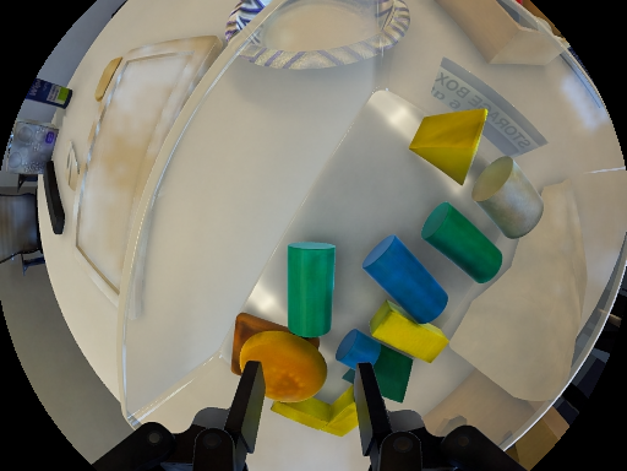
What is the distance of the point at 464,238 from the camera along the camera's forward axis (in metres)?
0.115

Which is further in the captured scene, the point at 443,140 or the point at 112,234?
the point at 112,234

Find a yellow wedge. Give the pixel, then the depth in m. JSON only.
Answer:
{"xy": [436, 133], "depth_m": 0.118}

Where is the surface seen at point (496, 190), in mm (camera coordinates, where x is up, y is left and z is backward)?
(28, -115, -103)

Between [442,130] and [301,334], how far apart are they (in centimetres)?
16.1

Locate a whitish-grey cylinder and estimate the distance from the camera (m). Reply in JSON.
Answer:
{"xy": [511, 193], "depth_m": 0.096}

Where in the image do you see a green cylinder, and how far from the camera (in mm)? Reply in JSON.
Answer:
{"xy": [307, 299], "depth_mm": 130}

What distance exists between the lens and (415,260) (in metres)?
0.127

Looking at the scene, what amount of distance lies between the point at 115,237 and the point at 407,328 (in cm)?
30.8

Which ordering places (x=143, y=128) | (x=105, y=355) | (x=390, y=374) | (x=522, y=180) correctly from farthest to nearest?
(x=105, y=355)
(x=143, y=128)
(x=390, y=374)
(x=522, y=180)

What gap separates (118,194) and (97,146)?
108 millimetres

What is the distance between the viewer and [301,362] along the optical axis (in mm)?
135

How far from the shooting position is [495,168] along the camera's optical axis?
11.5cm

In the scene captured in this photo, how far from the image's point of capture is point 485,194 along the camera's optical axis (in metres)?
0.114

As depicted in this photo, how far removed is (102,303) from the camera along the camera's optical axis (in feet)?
0.698

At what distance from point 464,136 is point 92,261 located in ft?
1.391

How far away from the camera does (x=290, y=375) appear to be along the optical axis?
132 mm

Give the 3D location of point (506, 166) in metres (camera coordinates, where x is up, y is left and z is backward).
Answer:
(0.046, -0.128, -0.101)

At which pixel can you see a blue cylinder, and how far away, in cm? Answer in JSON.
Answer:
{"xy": [385, 265], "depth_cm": 12.3}

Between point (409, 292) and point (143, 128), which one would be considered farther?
point (143, 128)

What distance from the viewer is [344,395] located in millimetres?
163
